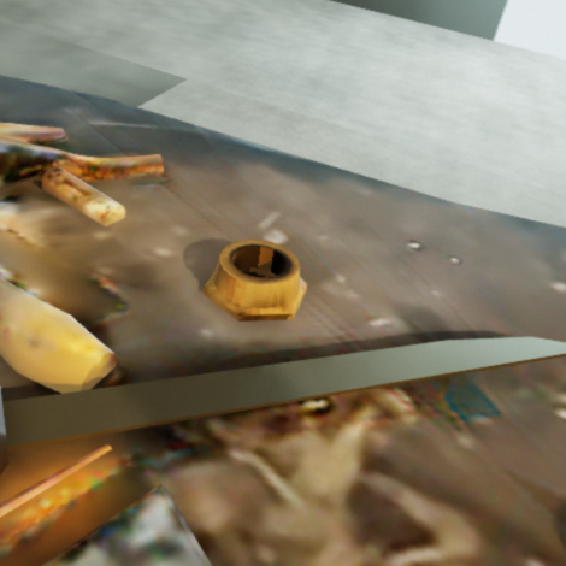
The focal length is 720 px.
From this photo, how wide is the large brass nut seen at <259, 254> (centimeters)?
Answer:
roughly 2.4 cm
Between the large brass nut seen at <259, 254> and the yellowish tapered chunk seen at <47, 360>, how far is it (centimeters)?
Answer:
roughly 6.9 cm
Let me know the depth of the yellowish tapered chunk seen at <47, 360>. Measure in centimeters.
Answer:
roughly 15.8 cm
